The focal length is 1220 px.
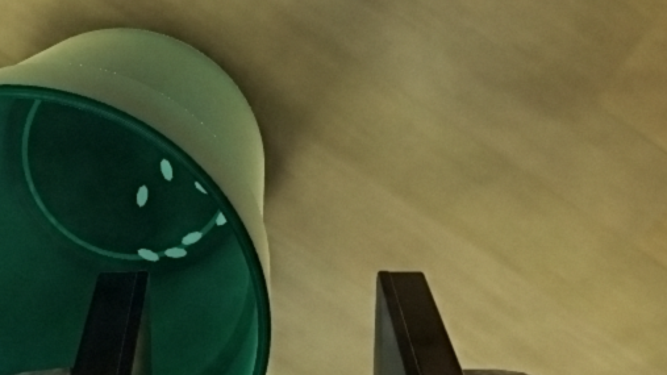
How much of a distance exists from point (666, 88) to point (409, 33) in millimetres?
53

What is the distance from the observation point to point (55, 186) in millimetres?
264

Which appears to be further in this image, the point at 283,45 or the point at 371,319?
the point at 371,319

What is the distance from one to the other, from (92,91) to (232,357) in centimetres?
5.8

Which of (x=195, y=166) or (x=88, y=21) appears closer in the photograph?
(x=195, y=166)

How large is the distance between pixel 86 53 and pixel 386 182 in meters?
0.076

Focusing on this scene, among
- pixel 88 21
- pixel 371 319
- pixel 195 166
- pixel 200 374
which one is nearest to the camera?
pixel 195 166

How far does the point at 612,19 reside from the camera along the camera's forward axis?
9.82 inches

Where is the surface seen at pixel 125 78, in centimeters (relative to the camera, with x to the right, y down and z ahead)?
(-3.4, -1.8, 19.5)

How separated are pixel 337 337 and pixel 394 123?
52 millimetres

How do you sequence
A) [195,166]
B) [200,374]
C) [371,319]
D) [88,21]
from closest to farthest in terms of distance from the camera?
[195,166] < [200,374] < [88,21] < [371,319]

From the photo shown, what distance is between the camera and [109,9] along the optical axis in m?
0.252

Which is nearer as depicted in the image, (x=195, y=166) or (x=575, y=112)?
(x=195, y=166)

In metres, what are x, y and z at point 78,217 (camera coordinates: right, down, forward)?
(-0.056, 0.007, 0.266)

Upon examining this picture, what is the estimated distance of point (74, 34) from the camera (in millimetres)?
254

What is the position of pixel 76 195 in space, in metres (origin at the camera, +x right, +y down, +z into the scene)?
(-0.056, 0.002, 0.265)

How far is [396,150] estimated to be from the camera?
261 millimetres

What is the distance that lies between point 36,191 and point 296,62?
0.064 metres

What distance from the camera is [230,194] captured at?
0.598 ft

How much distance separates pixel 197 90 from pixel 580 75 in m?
0.082

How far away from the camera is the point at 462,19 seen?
250mm

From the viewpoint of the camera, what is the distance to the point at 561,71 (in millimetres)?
253

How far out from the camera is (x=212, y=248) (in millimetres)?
267
